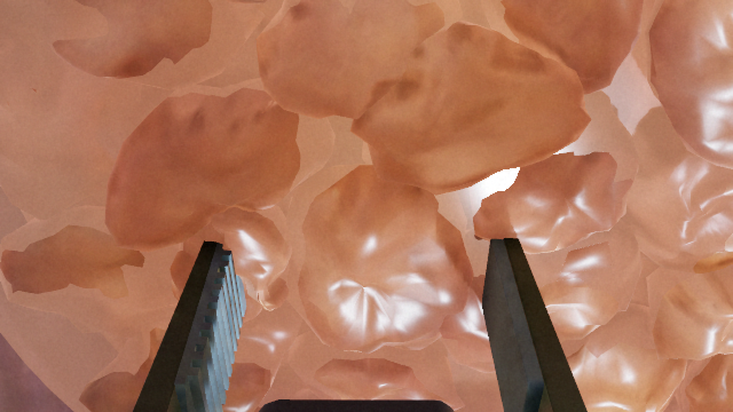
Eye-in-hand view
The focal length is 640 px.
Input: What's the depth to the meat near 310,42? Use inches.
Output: 5.1
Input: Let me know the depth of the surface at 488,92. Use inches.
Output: 5.0
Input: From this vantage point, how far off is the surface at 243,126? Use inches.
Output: 5.3
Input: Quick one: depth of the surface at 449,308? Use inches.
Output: 6.6
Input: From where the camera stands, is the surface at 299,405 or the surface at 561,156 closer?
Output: surface at 299,405
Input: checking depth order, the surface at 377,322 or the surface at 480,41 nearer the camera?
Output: surface at 480,41
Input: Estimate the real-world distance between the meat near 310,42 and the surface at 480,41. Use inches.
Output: 1.3
